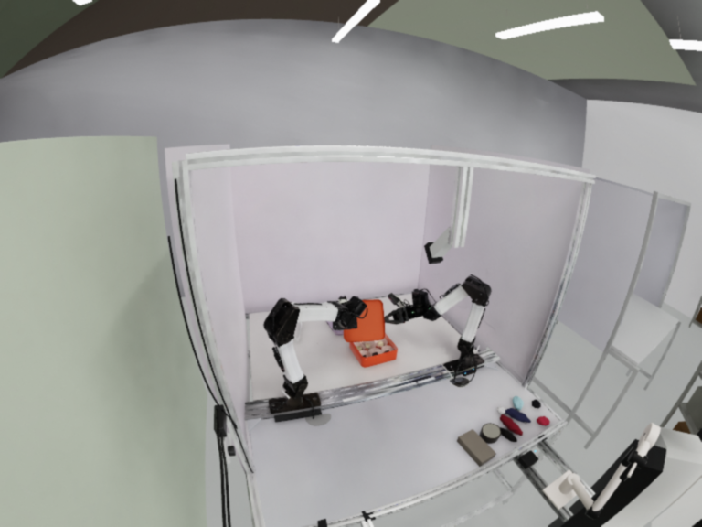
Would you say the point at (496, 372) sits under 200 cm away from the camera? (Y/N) Y
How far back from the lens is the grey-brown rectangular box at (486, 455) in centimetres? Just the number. 86.0
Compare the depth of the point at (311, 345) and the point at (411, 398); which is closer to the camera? point at (411, 398)
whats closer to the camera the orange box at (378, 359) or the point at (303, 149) point at (303, 149)
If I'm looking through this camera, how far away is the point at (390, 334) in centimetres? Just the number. 161.1
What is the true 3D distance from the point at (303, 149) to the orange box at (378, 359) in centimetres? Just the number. 108.6
